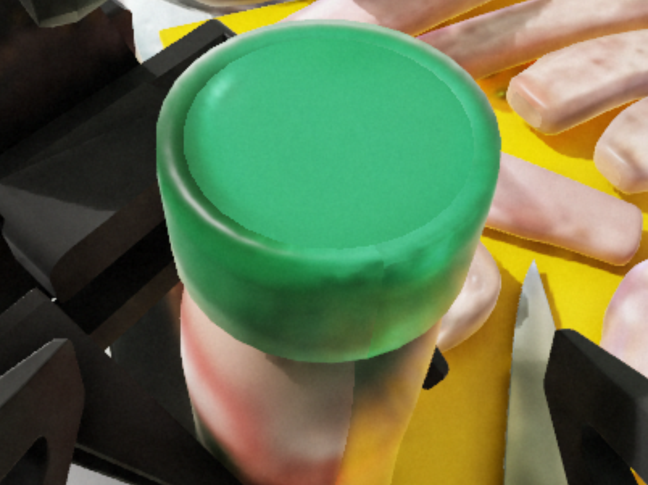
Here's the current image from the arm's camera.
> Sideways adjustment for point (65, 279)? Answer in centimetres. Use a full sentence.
For the fingers to line up with point (65, 279), the hand should shift 5.1 cm left.
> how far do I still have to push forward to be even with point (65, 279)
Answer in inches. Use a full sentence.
The forward offset of point (65, 279) from the gripper's fingertips along the approach axis is 0.9 in.
